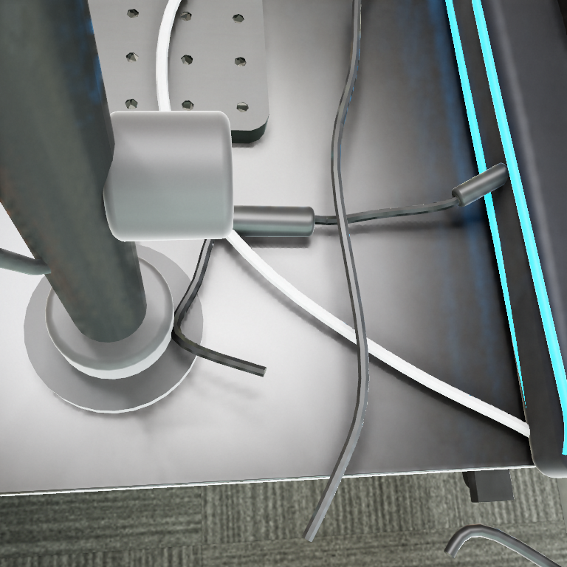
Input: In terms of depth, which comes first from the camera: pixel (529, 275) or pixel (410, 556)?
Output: pixel (529, 275)
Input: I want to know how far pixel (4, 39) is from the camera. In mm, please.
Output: 87
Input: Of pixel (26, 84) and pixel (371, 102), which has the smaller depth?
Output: pixel (26, 84)
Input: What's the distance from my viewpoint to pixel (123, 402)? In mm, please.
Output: 258
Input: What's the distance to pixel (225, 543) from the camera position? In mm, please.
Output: 1017
